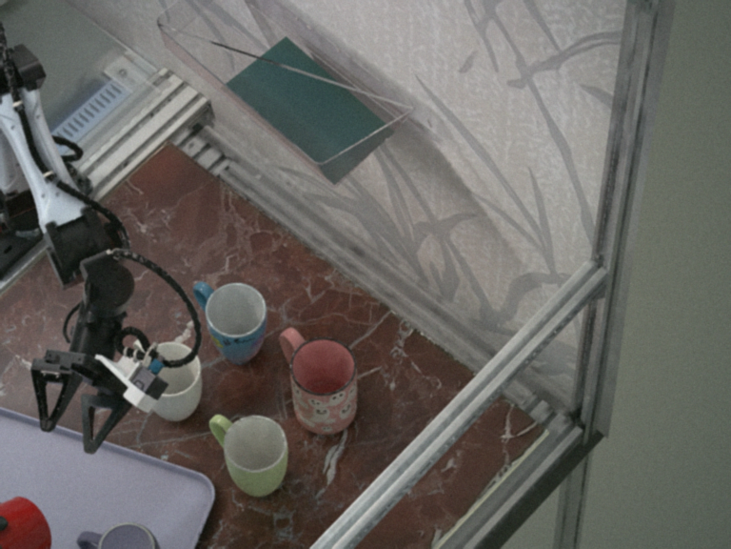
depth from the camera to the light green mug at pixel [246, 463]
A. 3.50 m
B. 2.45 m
A
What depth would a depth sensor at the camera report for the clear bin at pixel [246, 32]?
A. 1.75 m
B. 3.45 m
B
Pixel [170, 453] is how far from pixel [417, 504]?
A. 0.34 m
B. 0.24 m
A
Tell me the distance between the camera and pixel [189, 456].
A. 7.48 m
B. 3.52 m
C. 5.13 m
B
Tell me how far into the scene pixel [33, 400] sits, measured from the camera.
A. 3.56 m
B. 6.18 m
A
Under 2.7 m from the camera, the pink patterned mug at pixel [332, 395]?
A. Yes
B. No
B
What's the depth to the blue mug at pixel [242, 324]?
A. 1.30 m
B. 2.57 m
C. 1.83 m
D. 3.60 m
D
